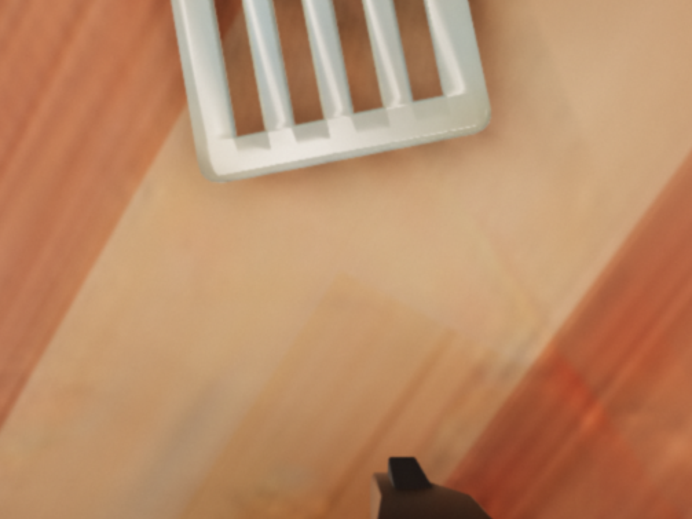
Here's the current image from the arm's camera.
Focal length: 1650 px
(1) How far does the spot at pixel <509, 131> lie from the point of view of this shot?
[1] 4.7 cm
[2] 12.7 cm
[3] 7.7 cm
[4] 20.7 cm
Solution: 4
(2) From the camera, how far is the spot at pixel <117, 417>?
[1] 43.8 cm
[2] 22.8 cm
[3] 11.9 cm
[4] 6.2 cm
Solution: 2
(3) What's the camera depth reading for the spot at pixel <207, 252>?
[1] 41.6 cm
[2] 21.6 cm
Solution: 2
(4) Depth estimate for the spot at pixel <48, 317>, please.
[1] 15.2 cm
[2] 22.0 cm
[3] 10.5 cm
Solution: 2
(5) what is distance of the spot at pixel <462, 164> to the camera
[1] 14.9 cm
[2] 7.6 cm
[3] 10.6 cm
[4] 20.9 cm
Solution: 4
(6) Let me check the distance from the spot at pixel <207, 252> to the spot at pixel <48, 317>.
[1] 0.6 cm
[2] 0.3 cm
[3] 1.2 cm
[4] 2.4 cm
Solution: 4
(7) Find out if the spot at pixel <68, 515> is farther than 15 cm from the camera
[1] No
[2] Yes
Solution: 2
